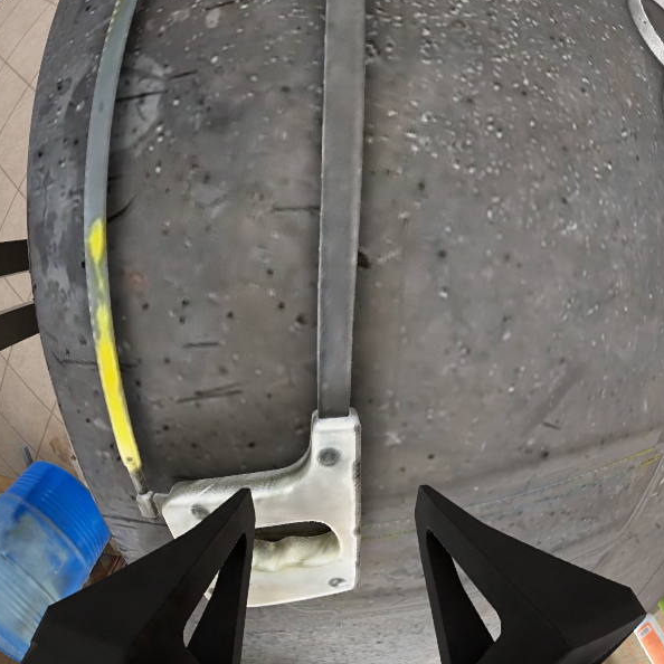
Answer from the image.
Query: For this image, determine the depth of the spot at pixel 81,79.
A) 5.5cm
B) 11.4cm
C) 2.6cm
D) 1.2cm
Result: B
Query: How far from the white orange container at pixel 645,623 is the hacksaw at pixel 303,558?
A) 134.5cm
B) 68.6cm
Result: B
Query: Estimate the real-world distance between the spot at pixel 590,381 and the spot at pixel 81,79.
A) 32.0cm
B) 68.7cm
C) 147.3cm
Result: A
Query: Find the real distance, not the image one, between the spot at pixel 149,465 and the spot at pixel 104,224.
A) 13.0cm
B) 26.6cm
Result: A
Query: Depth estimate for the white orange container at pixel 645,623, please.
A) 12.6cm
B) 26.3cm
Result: B
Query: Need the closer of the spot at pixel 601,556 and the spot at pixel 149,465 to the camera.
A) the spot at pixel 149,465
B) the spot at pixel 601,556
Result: A
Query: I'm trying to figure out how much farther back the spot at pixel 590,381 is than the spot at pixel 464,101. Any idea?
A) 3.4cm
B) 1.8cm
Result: A
